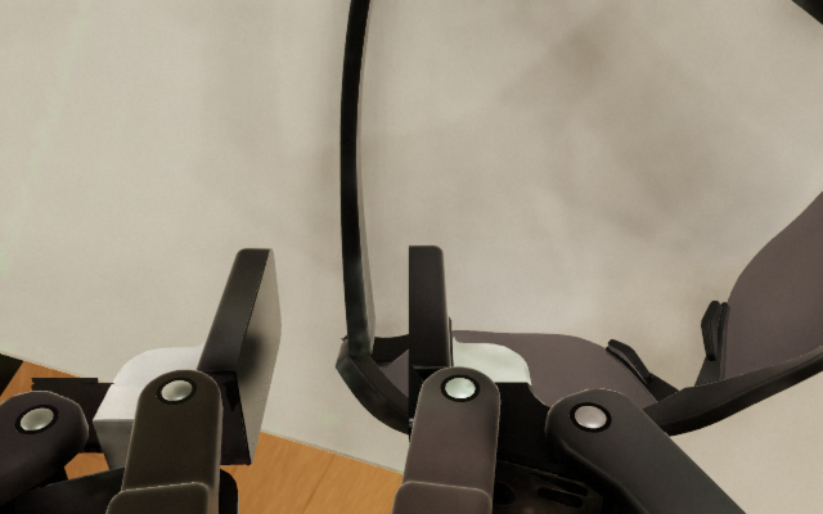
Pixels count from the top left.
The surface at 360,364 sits 3.2 cm from the gripper's fingertips.
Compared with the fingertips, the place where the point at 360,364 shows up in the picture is lower.
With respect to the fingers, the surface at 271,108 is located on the left.
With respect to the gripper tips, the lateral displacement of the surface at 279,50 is 1.4 cm left.
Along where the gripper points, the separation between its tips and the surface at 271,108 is 3.9 cm.
